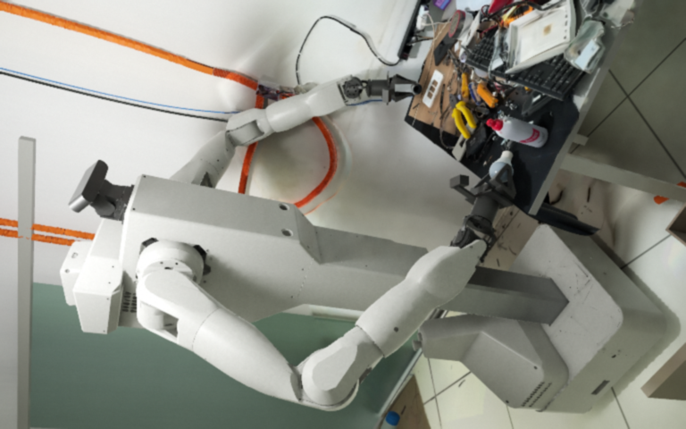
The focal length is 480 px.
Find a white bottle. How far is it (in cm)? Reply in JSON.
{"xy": [537, 133], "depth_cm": 107.9}
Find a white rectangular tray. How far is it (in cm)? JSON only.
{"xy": [550, 30], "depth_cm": 109.9}
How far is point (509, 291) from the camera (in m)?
1.537
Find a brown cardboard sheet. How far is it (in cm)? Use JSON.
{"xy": [428, 119], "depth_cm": 166.4}
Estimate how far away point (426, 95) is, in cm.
169.6
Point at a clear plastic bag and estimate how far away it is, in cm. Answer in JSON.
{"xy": [591, 48], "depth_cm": 95.1}
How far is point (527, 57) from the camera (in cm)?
112.2
